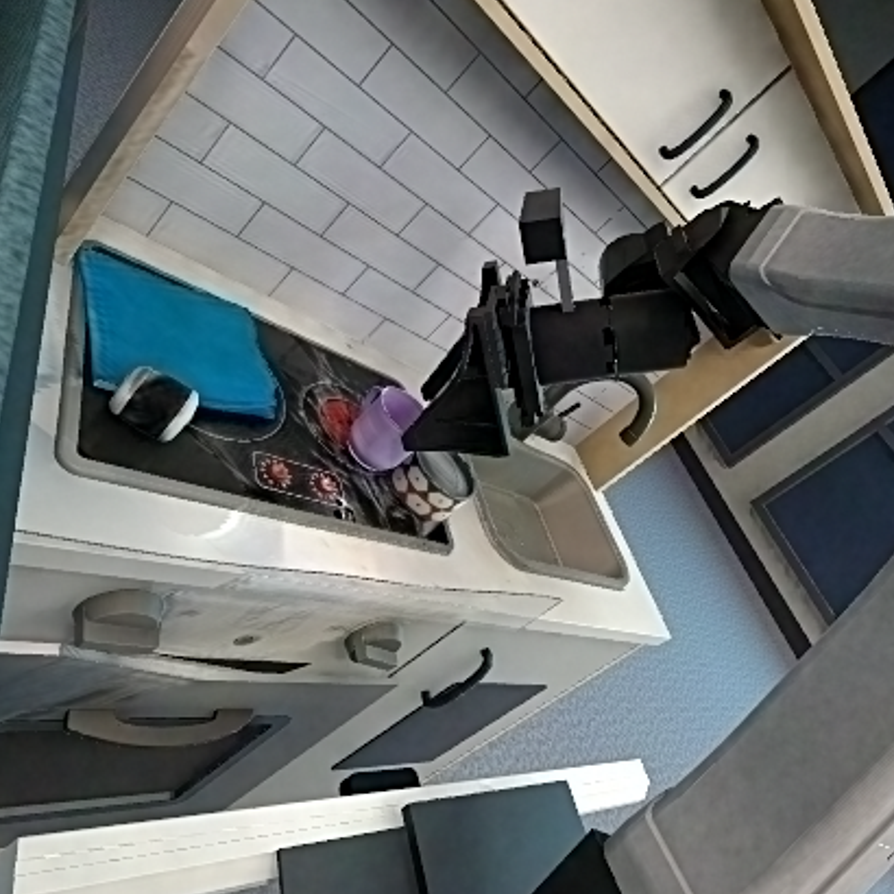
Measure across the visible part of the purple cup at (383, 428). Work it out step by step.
Real size ≈ 6.4 cm
Endpoints: (372, 468), (396, 388)
Size in pixels = √((396 − 372)² + (468 − 388)²) = 84 px
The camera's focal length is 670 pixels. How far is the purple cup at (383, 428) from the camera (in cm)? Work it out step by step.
Distance = focal length × real size / size in pixels = 670 × 6.4 / 84 = 51.0 cm
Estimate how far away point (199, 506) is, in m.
0.376
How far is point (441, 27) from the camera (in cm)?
45.0
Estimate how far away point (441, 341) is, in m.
0.665
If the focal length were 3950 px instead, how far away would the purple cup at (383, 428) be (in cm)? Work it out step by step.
Distance = focal length × real size / size in pixels = 3950 × 6.4 / 84 = 301.0 cm
